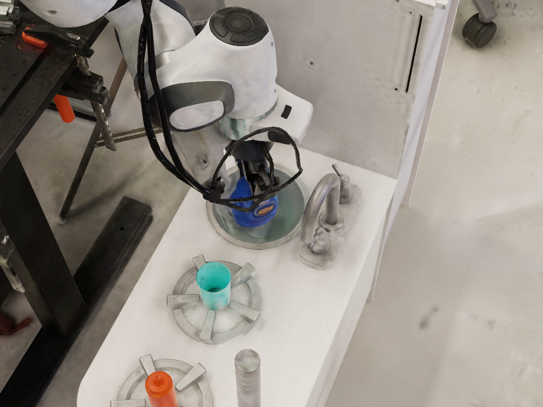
- the caster wheel at column 478, row 35 camera distance: 2.09 m
- depth to the red ketchup bottle at column 157, row 390: 1.08 m
- depth of pixel column 116, row 245: 1.80 m
- sensor-to-faucet handle at column 318, row 246 distance: 1.27 m
- depth of the teal cup at column 219, row 274: 1.23 m
- the faucet spout at column 324, row 187 depth (from camera): 1.17 m
- farther from lens, pixel column 155, row 69 or pixel column 298, row 27: pixel column 298, row 27
